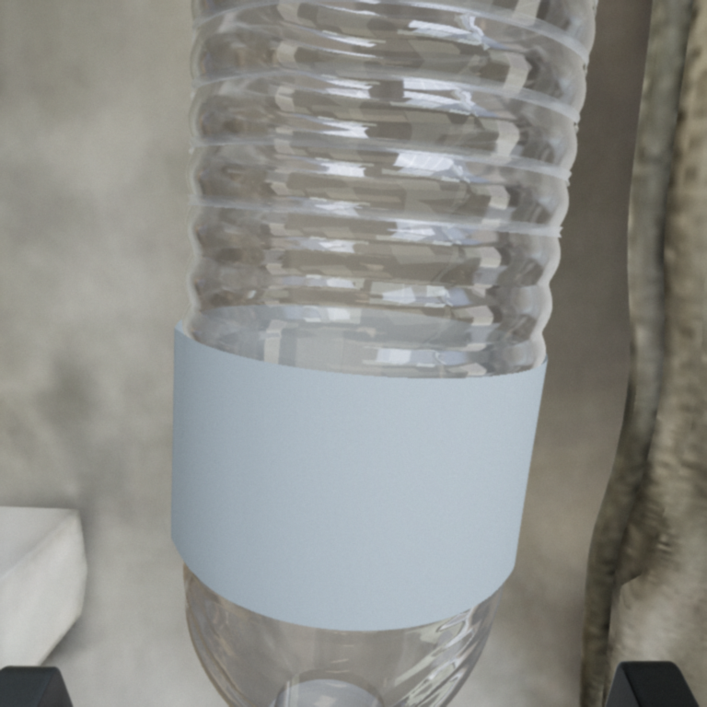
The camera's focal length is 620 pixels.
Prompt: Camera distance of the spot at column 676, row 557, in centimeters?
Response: About 9.9 cm from the camera.

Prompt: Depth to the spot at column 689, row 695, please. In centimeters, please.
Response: Somewhere near 7.5 cm.

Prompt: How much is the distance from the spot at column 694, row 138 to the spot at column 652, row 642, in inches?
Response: Around 3.4 in.

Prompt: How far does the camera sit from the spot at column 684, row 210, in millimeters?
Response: The camera is 80 mm from the spot at column 684, row 210.

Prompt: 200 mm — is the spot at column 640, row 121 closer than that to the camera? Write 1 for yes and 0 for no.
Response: 1

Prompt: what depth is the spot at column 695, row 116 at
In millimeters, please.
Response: That's 77 mm.

